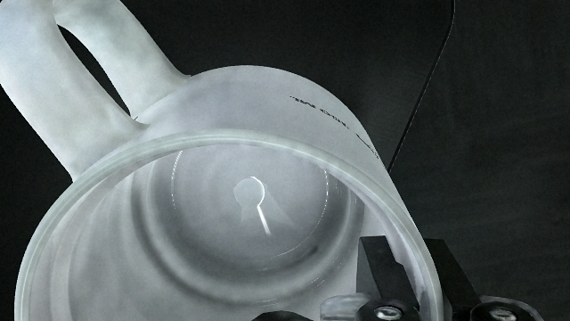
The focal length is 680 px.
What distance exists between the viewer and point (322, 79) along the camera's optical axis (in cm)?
26.8

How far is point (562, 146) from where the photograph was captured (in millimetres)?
1289

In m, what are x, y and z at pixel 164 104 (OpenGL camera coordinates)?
(-0.030, 0.014, -0.170)

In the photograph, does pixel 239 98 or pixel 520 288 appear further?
pixel 520 288

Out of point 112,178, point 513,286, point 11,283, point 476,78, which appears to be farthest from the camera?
point 513,286

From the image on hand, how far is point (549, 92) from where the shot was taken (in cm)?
126.2

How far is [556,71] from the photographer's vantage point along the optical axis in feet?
4.11

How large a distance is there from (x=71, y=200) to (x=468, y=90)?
120.0cm

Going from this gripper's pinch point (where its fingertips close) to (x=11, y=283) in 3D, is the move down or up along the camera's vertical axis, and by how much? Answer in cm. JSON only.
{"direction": "down", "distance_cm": 2.4}

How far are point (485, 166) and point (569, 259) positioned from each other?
0.867ft

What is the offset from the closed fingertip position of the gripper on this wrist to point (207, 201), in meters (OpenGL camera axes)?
(-0.054, 0.015, -0.058)

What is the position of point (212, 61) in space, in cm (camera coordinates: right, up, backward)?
(-2.8, 3.9, -26.5)

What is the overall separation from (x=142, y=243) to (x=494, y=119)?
115.1cm

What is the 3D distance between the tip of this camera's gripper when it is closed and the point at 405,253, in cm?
2.5

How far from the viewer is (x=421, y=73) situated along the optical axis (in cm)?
26.8

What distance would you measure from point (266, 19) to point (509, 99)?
1.09 meters

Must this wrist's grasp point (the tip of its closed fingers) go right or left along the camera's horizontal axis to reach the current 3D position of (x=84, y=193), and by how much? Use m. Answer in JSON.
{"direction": "left", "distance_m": 0.067}

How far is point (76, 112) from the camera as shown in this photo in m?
0.14

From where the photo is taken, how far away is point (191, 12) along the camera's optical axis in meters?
0.26

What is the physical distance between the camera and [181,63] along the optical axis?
0.27 metres

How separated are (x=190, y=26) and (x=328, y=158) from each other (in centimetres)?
14.9

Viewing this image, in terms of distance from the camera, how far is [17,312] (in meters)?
0.14

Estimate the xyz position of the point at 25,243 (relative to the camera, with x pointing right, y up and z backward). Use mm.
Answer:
(-108, -35, -283)

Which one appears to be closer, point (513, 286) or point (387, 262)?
point (387, 262)

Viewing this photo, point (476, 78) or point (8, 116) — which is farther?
point (476, 78)

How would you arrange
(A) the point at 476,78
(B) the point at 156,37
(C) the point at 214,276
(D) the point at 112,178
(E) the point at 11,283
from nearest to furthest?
(D) the point at 112,178 < (C) the point at 214,276 < (B) the point at 156,37 < (E) the point at 11,283 < (A) the point at 476,78

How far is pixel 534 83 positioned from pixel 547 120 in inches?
3.03
